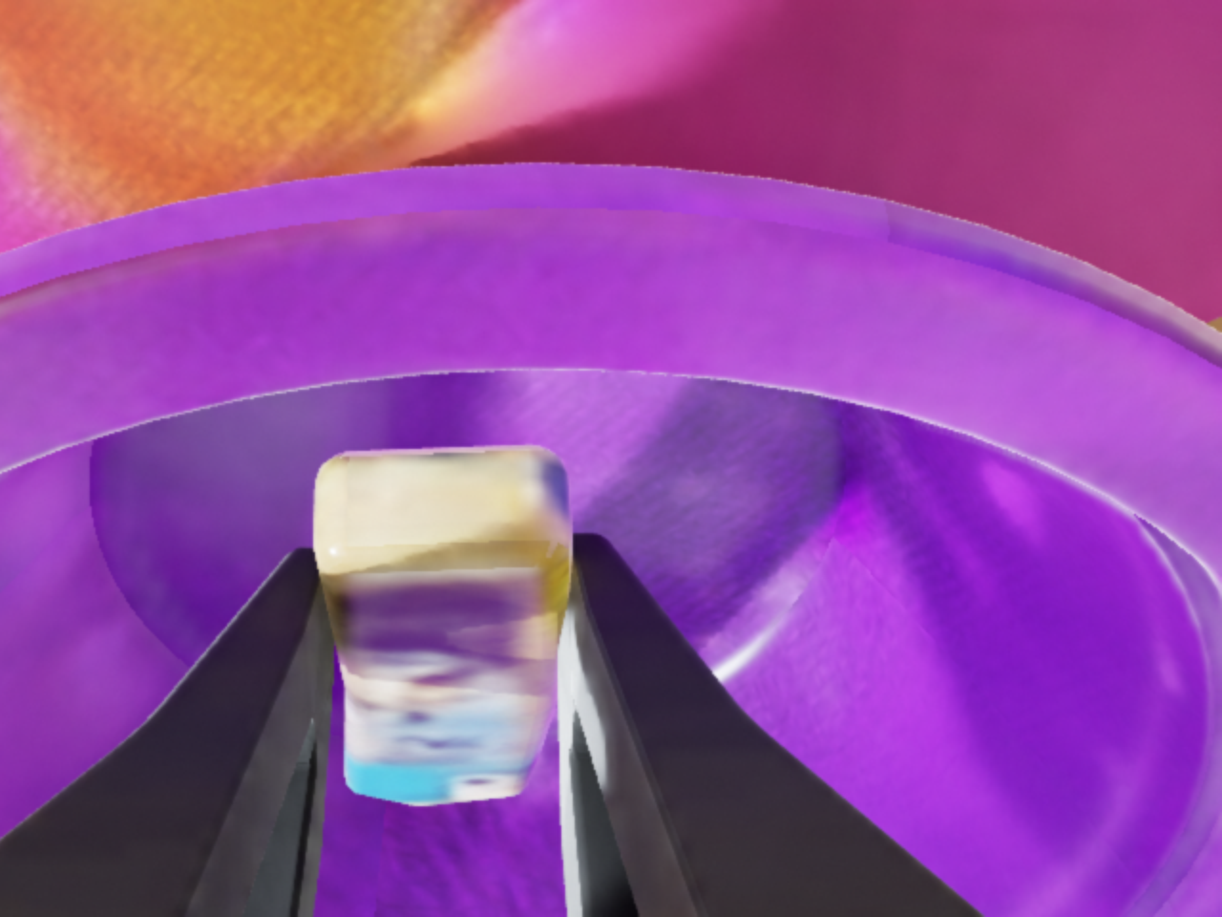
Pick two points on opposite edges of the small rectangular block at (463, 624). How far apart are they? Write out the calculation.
Physical size ≈ 1.9 cm
Endpoints: (332, 630), (563, 621)
Apparent size = √((563 - 332)² + (630 - 621)²) = 231 px
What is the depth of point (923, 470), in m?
0.145
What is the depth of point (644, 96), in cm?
13.3
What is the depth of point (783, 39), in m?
0.129
